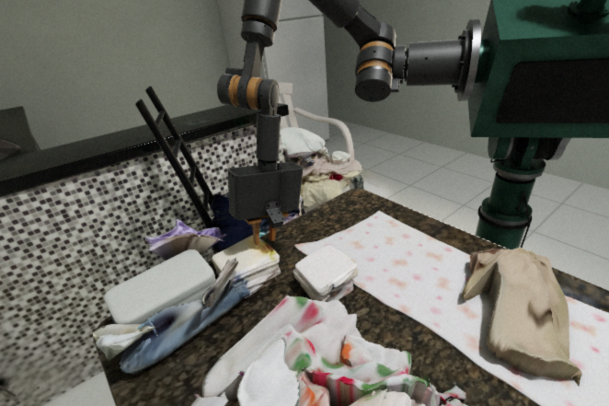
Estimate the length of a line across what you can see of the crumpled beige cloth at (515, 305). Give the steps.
Physical size ≈ 21.3 cm
Opposite edges: (504, 249), (530, 374)
Size in pixels = √((530 - 504)² + (374 - 249)²) = 128 px
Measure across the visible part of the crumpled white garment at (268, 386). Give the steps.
Physical size ≈ 7.6 cm
Opposite edges: (237, 394), (298, 380)
Size in pixels = √((298 - 237)² + (394 - 380)²) = 63 px
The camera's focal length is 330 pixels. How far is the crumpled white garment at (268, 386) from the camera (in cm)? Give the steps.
Distance = focal length × physical size / size in pixels = 330 × 7.6 / 63 = 39.8 cm
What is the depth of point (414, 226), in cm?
82.7
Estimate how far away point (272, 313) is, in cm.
51.4
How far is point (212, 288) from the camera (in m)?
0.56
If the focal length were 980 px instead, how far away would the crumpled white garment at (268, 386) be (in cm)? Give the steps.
Distance = focal length × physical size / size in pixels = 980 × 7.6 / 63 = 118.2 cm
